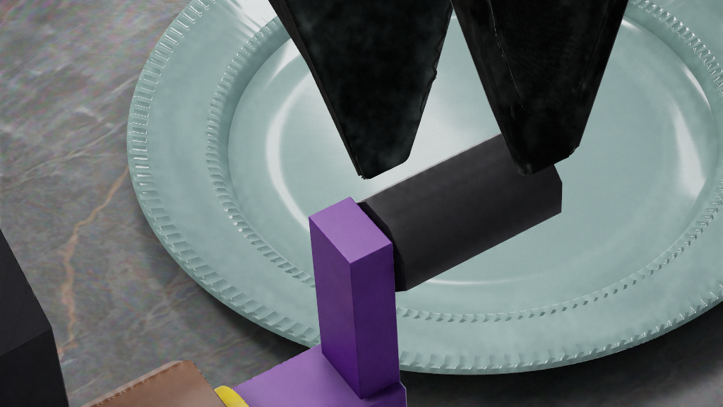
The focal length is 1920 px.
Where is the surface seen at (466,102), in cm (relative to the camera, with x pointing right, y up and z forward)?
(3.5, 3.4, 64.1)

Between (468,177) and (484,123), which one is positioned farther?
(484,123)

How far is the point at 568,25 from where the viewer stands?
14.04 inches

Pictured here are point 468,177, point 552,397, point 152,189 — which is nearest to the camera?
point 468,177

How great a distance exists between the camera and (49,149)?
2.105 feet

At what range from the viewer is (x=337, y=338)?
15.70 inches

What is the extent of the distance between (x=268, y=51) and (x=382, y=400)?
27.4cm

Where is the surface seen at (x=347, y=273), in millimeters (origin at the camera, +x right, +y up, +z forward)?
(-3, -14, 376)

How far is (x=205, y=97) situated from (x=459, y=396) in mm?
144

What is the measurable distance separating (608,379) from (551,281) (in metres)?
0.038

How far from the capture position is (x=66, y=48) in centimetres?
67.8

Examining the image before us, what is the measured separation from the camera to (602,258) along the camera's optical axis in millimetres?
587

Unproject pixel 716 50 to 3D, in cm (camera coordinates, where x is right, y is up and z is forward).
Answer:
(11.8, 5.1, 63.9)

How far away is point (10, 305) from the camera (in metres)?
0.302

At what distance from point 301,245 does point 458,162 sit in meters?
0.212

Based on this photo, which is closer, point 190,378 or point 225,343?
point 190,378

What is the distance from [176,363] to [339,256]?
49mm

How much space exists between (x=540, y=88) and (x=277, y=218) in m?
0.259

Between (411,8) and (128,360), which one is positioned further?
(128,360)

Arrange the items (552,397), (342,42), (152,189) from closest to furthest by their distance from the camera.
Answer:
(342,42) → (552,397) → (152,189)

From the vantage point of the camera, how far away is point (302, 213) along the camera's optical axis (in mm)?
608

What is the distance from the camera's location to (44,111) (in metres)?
0.655

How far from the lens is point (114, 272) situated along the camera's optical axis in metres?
0.601
